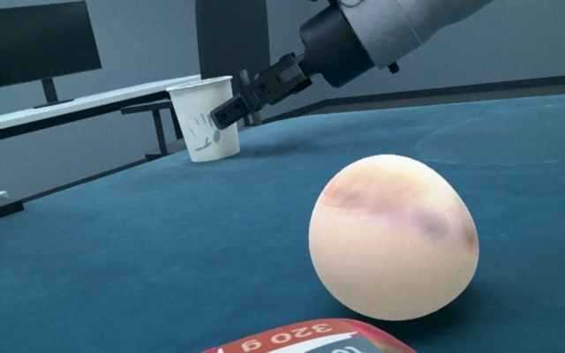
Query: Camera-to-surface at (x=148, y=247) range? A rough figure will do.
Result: It's roughly 0.38 m from the lens.
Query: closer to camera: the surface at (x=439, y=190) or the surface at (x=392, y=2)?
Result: I'd say the surface at (x=439, y=190).
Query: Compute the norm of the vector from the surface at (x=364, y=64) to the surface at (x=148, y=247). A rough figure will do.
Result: Looks like 0.31 m.
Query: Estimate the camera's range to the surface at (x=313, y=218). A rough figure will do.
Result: Roughly 0.22 m.
